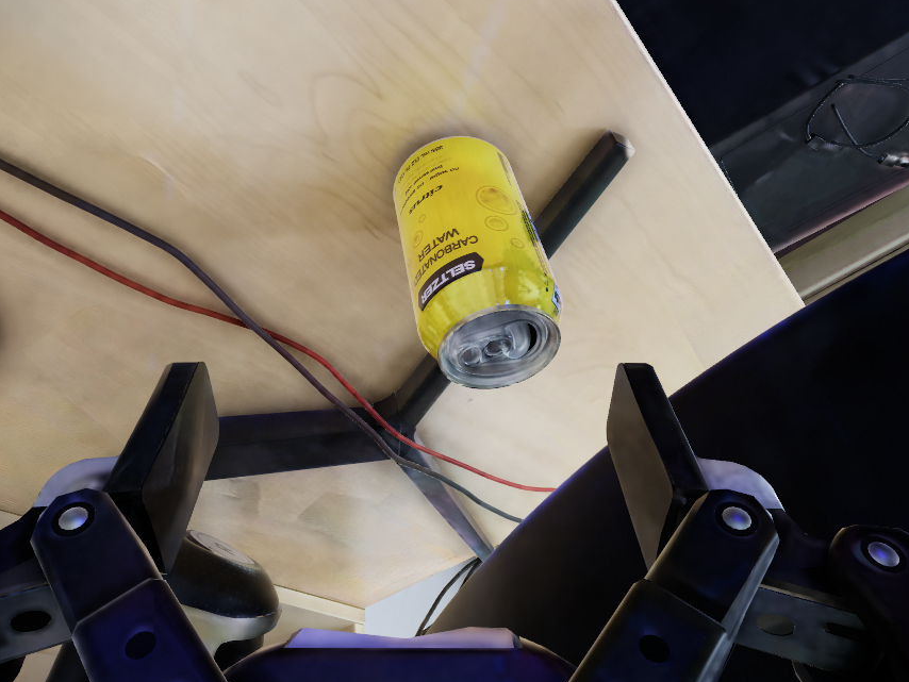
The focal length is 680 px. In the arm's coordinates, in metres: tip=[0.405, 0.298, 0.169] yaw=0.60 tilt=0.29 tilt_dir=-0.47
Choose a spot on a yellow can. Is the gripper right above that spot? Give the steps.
Yellow can: pixel (450, 182)
Where the gripper would land: (352, 1)
Error right in the picture ≈ 0.039 m
Error up in the picture ≈ -0.068 m
Picture right, in the arm's axes = (cos(yaw), sin(yaw)) = (cos(0.60), sin(0.60)) = (0.825, 0.565)
Picture up, in the arm's axes = (-sin(yaw), cos(yaw)) = (-0.565, 0.825)
Move = error right · picture right + error up · picture up = 0.039 · (0.825, 0.565) + (-0.068) · (-0.565, 0.825) = (0.071, -0.034) m
Target = tip + move = (0.405, 0.298) + (0.071, -0.034) = (0.476, 0.264) m
Distance to move = √(0.071² + (-0.034)²) = 0.079 m
Lined up (within 0.02 m)? 0.079 ≥ 0.02, so no
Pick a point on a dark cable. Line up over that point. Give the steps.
Dark cable: pixel (63, 196)
Where the gripper would land: (352, 1)
Error right in the picture ≈ -0.152 m
Error up in the picture ≈ -0.086 m
Picture right, in the arm's axes = (cos(yaw), sin(yaw)) = (cos(0.60), sin(0.60)) = (0.825, 0.565)
Picture up, in the arm's axes = (-sin(yaw), cos(yaw)) = (-0.565, 0.825)
Move = error right · picture right + error up · picture up = -0.152 · (0.825, 0.565) + (-0.086) · (-0.565, 0.825) = (-0.077, -0.157) m
Target = tip + move = (0.405, 0.298) + (-0.077, -0.157) = (0.328, 0.141) m
Distance to move = √((-0.077)² + (-0.157)²) = 0.175 m
Lined up to begin with (within 0.02 m)? 0.175 ≥ 0.02, so no
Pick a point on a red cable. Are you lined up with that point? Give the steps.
Red cable: pixel (21, 226)
Where the gripper would land: (352, 1)
Error right in the picture ≈ -0.180 m
Error up in the picture ≈ -0.104 m
Picture right, in the arm's axes = (cos(yaw), sin(yaw)) = (cos(0.60), sin(0.60)) = (0.825, 0.565)
Picture up, in the arm's axes = (-sin(yaw), cos(yaw)) = (-0.565, 0.825)
Move = error right · picture right + error up · picture up = -0.180 · (0.825, 0.565) + (-0.104) · (-0.565, 0.825) = (-0.090, -0.187) m
Target = tip + move = (0.405, 0.298) + (-0.090, -0.187) = (0.315, 0.111) m
Distance to move = √((-0.090)² + (-0.187)²) = 0.208 m
Lined up (within 0.02 m)? 0.208 ≥ 0.02, so no
